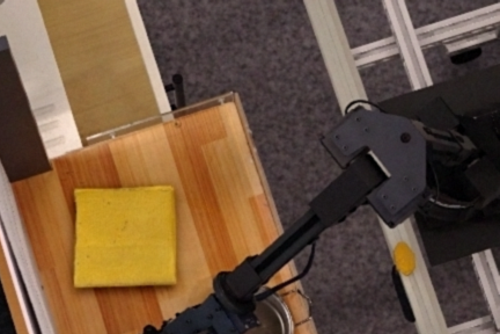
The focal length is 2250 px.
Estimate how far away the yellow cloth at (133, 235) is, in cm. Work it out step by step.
Real size: about 10.4 cm
Edge pixels: (75, 237), (175, 235)
Size in the image = sqrt((175 - 75)^2 + (237 - 235)^2) = 100 px
Distance = focal length * real size / size in the image = 2250 * 10.4 / 100 = 234.0 cm
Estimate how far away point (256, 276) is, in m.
2.04
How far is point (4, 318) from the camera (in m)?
2.95
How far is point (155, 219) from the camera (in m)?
2.33
